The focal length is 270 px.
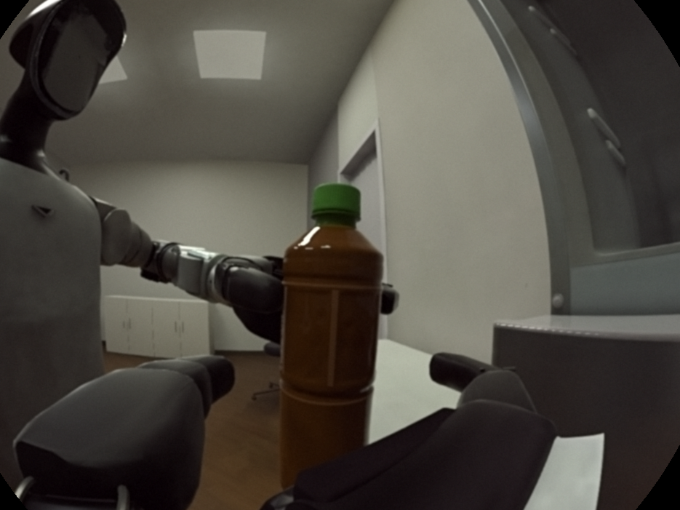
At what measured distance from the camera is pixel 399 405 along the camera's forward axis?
60.3 centimetres

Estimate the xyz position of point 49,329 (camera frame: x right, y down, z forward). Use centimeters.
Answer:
(-20.3, 5.3, 10.7)

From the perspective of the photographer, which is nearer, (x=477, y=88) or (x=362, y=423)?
(x=362, y=423)

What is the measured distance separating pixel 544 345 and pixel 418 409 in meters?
0.559

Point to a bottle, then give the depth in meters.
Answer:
[342, 320], 0.136 meters

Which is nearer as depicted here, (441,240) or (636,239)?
(636,239)

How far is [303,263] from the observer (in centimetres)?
14.1

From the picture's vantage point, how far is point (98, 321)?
0.602ft

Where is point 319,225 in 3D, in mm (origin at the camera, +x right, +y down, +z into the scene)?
(-12, -18, 159)

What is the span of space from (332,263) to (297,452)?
0.114 metres

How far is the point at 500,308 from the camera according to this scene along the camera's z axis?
76.6 centimetres

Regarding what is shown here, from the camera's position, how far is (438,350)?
1.066 metres

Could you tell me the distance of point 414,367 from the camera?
3.019 feet

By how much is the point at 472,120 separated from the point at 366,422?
3.515 feet

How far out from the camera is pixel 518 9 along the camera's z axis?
0.193 meters

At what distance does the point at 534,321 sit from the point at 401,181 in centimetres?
135.8

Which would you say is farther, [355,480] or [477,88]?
[477,88]

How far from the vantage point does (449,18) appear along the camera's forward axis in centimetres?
87.3
